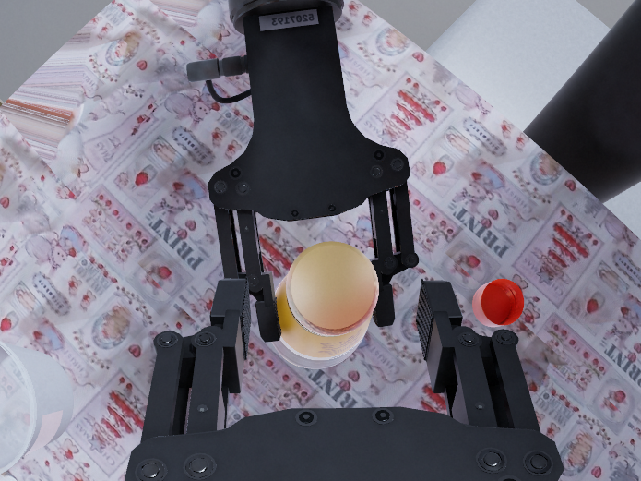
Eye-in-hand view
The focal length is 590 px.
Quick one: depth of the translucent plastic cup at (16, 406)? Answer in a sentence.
The translucent plastic cup at (16, 406) lies at roughly 44.3 centimetres from the camera.
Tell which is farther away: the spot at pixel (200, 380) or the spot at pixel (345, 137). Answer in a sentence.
In this photo, of the spot at pixel (200, 380) and the spot at pixel (345, 137), the more distant one is the spot at pixel (345, 137).
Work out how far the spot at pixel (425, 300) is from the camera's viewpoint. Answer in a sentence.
The spot at pixel (425, 300) is at a depth of 16.6 centimetres.
